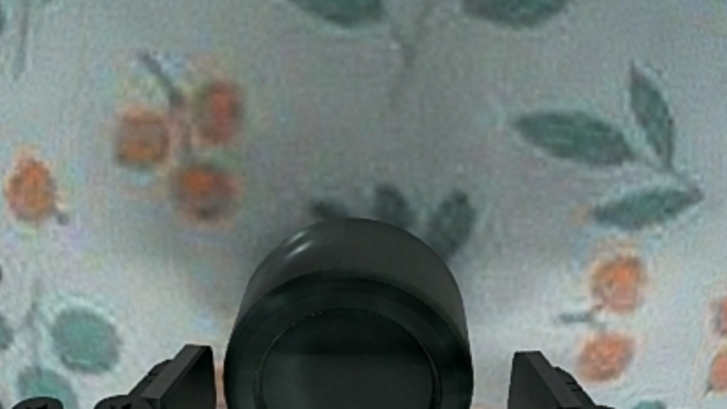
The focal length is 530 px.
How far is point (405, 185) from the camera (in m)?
0.17
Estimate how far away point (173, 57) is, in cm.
16.5
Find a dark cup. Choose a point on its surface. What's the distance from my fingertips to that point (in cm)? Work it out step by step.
Where the fingertips would meet: at (362, 374), depth ≈ 15.0 cm
Dark cup: at (331, 386), depth ≈ 13.2 cm
Forward = object depth − fingertip depth = 13.2 − 15.0 = -1.8 cm
Right of the fingertips ≈ -0.8 cm
Down from the fingertips ≈ -0.2 cm
Distance = √(forward² + right² + down²) = √((-1.8)² + (-0.8)² + (-0.2)²) = 2.0 cm
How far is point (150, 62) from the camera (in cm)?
16.6
